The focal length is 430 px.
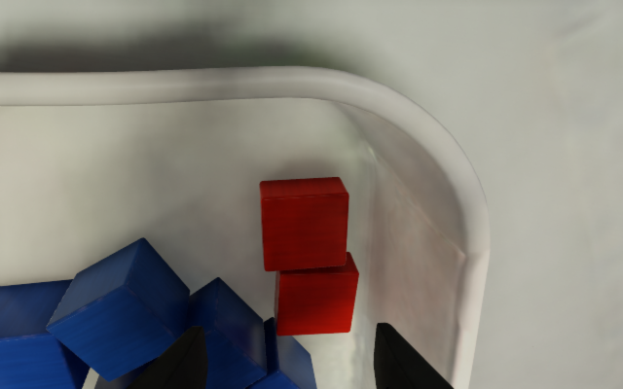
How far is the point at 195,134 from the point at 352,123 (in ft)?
0.185

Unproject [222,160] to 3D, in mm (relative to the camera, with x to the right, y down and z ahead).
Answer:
(-33, -12, 156)

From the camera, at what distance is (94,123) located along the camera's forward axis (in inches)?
5.65

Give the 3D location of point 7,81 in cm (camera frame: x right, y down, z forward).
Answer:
(-5.6, -2.1, 7.9)

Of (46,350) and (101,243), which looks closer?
(46,350)

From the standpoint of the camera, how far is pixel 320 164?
16.3cm

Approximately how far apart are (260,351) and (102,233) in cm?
7.6

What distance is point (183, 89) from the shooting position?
84 mm

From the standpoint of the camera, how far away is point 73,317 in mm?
139

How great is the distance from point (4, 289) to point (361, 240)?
0.139 m

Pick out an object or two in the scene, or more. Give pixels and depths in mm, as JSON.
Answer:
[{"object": "red block", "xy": [293, 205], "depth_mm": 151}]

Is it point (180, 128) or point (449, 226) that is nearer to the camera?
point (449, 226)

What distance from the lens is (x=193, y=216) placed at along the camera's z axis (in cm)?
16.4

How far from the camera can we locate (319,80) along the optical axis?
0.087 m

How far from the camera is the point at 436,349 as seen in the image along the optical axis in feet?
0.458

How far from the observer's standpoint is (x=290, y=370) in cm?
17.2

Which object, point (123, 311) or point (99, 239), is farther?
point (99, 239)

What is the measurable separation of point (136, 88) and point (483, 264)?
95mm
